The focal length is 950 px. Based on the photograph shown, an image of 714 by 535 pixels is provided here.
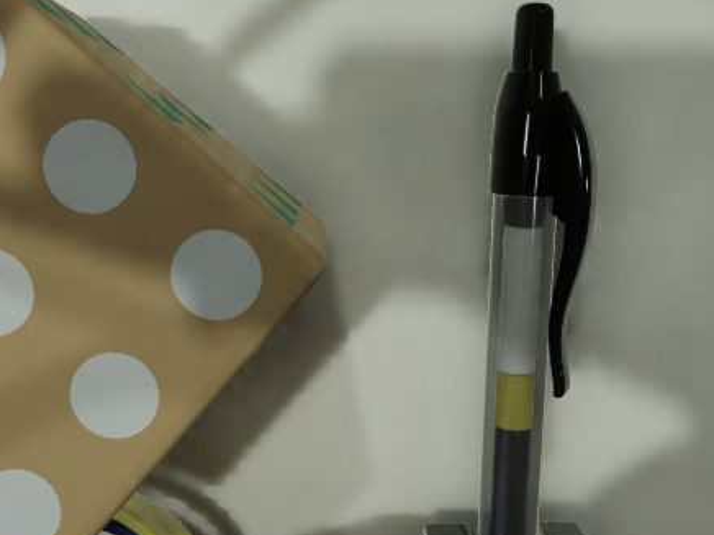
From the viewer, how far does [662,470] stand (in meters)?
0.172

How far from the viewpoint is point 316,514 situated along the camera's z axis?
17.0 cm

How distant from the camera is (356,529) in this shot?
0.560 feet

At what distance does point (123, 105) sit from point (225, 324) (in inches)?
1.06

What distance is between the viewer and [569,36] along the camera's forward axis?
0.162 m

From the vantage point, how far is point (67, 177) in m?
0.105

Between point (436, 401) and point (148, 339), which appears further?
point (436, 401)

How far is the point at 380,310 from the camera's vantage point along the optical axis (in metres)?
0.166

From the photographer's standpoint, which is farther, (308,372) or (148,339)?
(308,372)

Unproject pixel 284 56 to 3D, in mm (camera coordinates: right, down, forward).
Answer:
(-12, -35, 161)

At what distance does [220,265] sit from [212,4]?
0.224 feet

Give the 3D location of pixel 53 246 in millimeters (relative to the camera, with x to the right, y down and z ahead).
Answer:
(-34, -2, 106)

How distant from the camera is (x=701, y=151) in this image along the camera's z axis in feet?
0.542

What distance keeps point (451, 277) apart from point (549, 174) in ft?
0.105

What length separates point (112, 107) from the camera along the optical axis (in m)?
0.105

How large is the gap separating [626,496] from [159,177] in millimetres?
110
